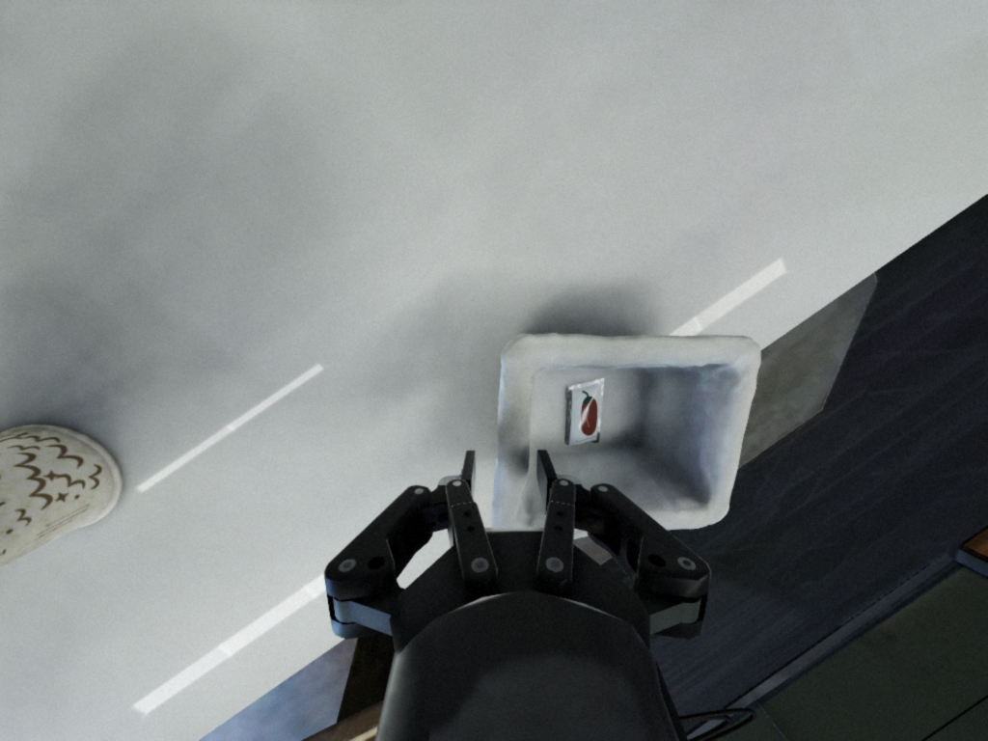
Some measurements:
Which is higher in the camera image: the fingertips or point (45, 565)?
the fingertips
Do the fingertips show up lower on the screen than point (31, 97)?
yes
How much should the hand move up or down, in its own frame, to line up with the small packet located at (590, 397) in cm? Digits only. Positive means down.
-2.0
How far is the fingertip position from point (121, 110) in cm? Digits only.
33.8
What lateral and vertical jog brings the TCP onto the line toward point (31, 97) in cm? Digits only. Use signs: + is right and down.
[-29.4, -22.8]
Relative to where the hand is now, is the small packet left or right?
right
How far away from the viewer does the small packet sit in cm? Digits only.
28.6
